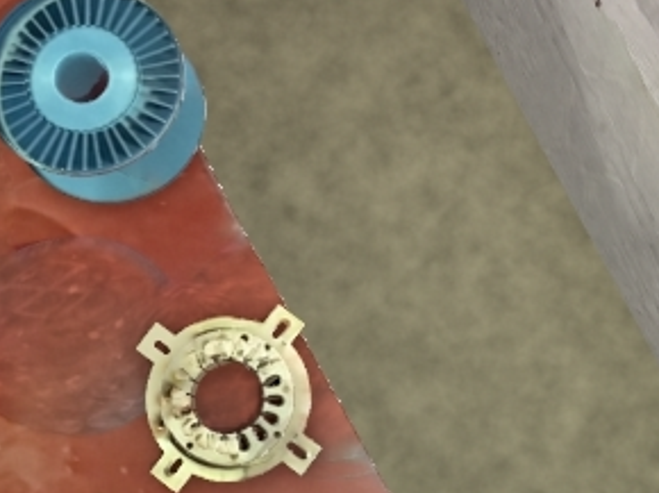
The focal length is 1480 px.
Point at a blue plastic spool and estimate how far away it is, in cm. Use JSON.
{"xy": [146, 87], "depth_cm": 96.0}
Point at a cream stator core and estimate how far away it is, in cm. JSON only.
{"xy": [207, 450], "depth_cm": 98.9}
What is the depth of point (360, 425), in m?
1.744
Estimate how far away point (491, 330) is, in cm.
175.3
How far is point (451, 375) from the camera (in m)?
1.747
